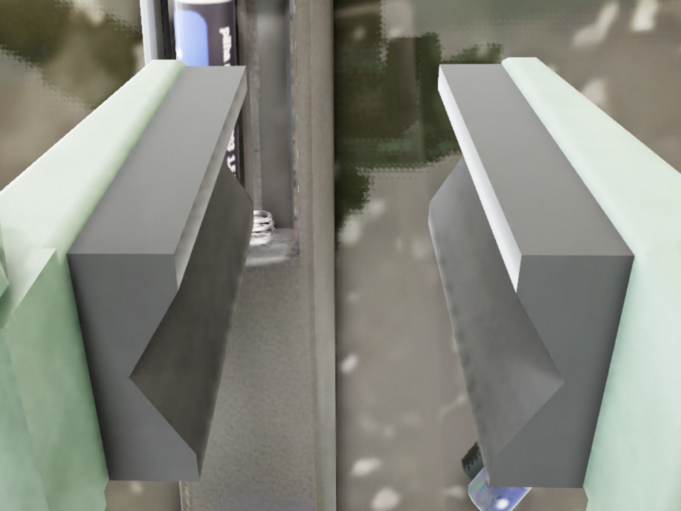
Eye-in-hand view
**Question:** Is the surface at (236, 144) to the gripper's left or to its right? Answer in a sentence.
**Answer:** With respect to the fingers, the surface at (236, 144) is located on the left.

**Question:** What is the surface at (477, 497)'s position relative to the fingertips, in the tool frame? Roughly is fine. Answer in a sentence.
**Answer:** The end effector reaches the surface at (477, 497) with its fingertips after moving 3 centimetres right, 9 centimetres down and 3 centimetres forward.

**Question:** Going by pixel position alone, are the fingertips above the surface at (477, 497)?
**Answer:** Yes.

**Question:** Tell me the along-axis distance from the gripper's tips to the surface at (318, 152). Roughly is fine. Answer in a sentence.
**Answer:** The approach depth from the fingertips to the surface at (318, 152) is about 4 centimetres.

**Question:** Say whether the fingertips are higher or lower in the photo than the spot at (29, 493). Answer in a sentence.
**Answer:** The fingertips are higher in the photo.

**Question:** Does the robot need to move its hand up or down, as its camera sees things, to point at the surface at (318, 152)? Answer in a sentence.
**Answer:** Judging by the wrist camera, the tool tip reaches alignment with the surface at (318, 152) by moving down.

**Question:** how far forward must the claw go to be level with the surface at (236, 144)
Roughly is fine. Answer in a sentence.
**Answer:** Ignoring sideways offset, the surface at (236, 144) is ahead of the fingertips along the gripper's pointing direction by 4 centimetres.

